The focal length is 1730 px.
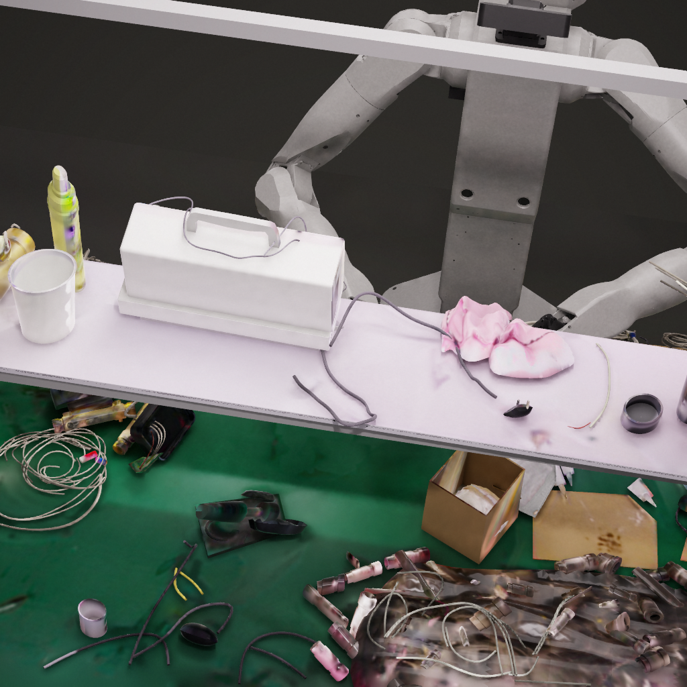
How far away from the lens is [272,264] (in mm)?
2981

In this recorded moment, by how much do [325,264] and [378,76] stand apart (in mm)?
687

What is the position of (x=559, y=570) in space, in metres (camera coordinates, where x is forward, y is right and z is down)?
(3.374, 0.422, 0.443)

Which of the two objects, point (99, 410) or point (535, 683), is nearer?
point (535, 683)

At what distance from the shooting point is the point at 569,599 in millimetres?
3316

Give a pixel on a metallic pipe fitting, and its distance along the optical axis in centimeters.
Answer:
(308, 594), 330.3 centimeters

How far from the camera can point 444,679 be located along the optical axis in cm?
315.9

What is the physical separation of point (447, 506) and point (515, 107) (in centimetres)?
80.5

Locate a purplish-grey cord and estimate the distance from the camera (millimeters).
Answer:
(349, 308), 3144 millimeters

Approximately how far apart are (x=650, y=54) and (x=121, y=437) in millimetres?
1322

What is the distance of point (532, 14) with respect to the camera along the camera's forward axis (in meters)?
3.266

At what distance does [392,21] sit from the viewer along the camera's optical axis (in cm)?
350.7

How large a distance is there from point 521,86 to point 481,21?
190 mm

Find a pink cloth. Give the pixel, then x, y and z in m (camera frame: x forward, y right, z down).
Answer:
(498, 342), at (3.126, 0.280, -0.002)

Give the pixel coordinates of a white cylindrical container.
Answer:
[43, 310]

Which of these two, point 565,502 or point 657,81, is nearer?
point 657,81

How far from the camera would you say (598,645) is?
3.221m

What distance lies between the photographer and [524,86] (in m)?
3.411

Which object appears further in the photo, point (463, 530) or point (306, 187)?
point (306, 187)

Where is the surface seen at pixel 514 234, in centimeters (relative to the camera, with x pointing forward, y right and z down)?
(377.2, 37.2, -23.8)

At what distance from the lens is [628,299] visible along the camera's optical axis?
3373mm
